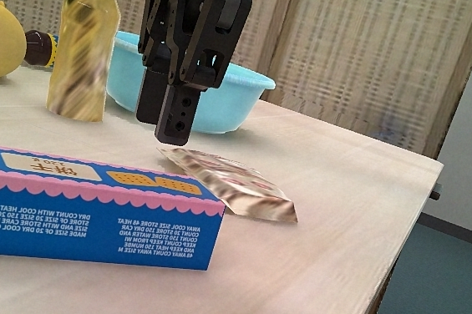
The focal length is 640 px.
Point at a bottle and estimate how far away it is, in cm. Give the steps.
Location: (71, 78)
Edges: (56, 47), (111, 56)
Apparent size = √((111 − 56)² + (56 − 47)²) = 56 px
Actual size ≈ 6.1 cm
Depth = focal length × actual size / apparent size = 640 × 6.1 / 56 = 69.7 cm
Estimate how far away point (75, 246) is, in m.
0.367
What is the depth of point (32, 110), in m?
0.707
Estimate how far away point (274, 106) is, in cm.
146.3
